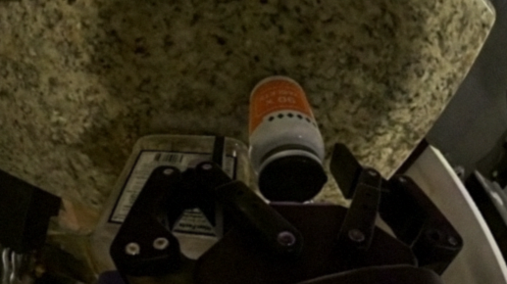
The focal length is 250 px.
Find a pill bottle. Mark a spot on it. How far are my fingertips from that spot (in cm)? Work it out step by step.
Where the fingertips would meet: pixel (278, 147), depth: about 17.2 cm
Pill bottle: pixel (278, 98), depth: about 16.9 cm
Forward = object depth - fingertip depth = 16.9 - 17.2 = -0.3 cm
Right of the fingertips: about 0.0 cm
Down from the fingertips: about -3.5 cm
Distance = sqrt(forward^2 + right^2 + down^2) = sqrt((-0.3)^2 + 0.0^2 + (-3.5)^2) = 3.5 cm
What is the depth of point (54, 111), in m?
0.233
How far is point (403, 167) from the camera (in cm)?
148.8
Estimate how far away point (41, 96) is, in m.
0.219
